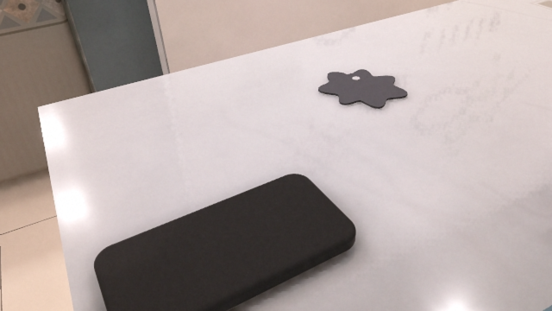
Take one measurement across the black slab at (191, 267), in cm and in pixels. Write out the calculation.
True size ≈ 15.8 cm
Endpoints: (104, 303), (339, 209)
Apparent size = sqrt((339 - 104)^2 + (303 - 209)^2) = 253 px
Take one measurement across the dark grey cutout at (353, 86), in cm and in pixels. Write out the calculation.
True size ≈ 8.4 cm
Endpoints: (324, 84), (407, 92)
Apparent size = sqrt((407 - 324)^2 + (92 - 84)^2) = 83 px
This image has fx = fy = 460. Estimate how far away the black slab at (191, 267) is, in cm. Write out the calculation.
Distance from the camera = focal length * true size / apparent size = 460 * 15.8 / 253 = 28.7 cm
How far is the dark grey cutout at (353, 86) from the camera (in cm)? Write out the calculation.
Distance from the camera = focal length * true size / apparent size = 460 * 8.4 / 83 = 46.6 cm
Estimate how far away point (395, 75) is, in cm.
49.2
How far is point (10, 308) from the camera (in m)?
1.173
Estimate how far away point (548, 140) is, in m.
0.385
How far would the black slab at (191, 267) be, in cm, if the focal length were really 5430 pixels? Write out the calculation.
Distance from the camera = focal length * true size / apparent size = 5430 * 15.8 / 253 = 339.1 cm
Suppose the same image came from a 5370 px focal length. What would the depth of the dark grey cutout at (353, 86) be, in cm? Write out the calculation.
Distance from the camera = focal length * true size / apparent size = 5370 * 8.4 / 83 = 543.5 cm
